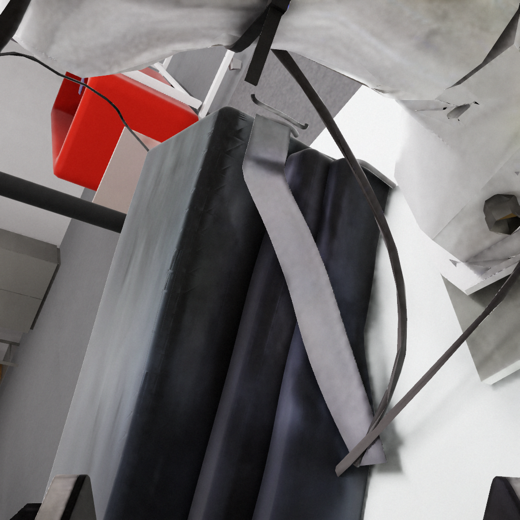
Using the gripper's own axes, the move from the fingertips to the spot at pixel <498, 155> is fourteen centimetres right, two centimetres up and twenty-five centimetres forward.
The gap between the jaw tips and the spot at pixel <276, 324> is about forty-one centimetres.
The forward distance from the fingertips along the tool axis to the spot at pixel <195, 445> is thirty-three centimetres.
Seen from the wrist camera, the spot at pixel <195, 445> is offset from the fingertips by seven centimetres left.
